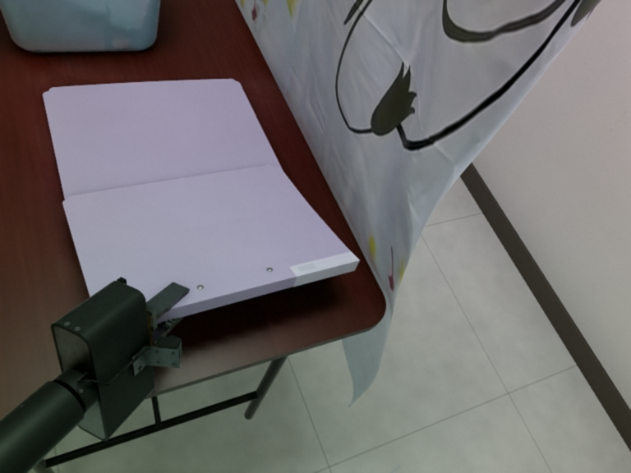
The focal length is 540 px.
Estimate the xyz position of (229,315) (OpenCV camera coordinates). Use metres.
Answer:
(-0.116, 0.107, 0.729)

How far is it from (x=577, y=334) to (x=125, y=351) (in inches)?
61.53

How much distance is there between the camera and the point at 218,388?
1.411 m

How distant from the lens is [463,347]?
165.7 centimetres

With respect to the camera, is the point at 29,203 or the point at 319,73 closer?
the point at 29,203

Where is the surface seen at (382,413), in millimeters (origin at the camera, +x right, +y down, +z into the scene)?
(183, 484, 1483)

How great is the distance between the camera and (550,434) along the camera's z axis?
1.572 meters

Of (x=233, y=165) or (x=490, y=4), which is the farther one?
(x=233, y=165)

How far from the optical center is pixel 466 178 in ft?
6.640

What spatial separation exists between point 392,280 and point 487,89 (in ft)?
1.059

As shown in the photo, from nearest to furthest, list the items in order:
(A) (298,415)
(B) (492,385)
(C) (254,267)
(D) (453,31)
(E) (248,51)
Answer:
(D) (453,31) → (C) (254,267) → (E) (248,51) → (A) (298,415) → (B) (492,385)

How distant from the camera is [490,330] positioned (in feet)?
5.625

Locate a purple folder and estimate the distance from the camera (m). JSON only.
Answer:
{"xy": [196, 220], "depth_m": 0.727}

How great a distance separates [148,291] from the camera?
60.9 cm

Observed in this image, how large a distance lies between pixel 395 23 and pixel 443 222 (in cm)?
133.1

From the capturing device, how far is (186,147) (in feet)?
2.766

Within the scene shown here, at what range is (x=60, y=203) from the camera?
0.757 meters

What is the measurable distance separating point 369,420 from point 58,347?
1.116m
